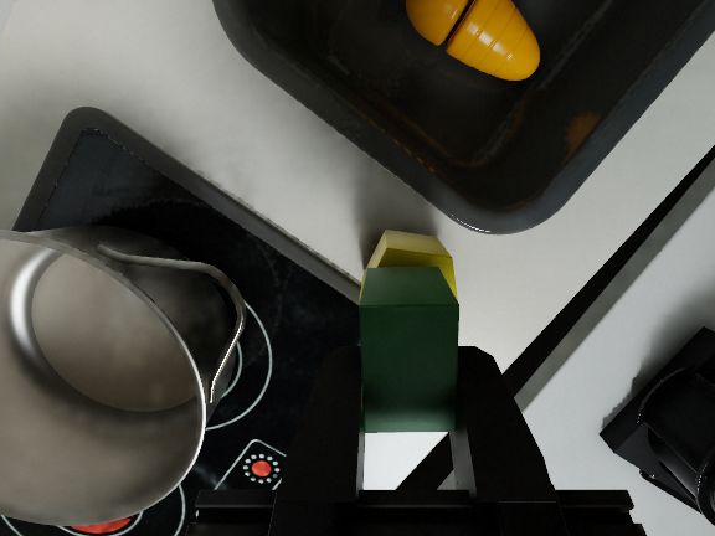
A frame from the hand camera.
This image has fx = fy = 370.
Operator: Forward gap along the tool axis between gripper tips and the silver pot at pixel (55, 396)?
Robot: ~2.5 centimeters
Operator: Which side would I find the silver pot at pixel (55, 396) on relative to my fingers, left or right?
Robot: left
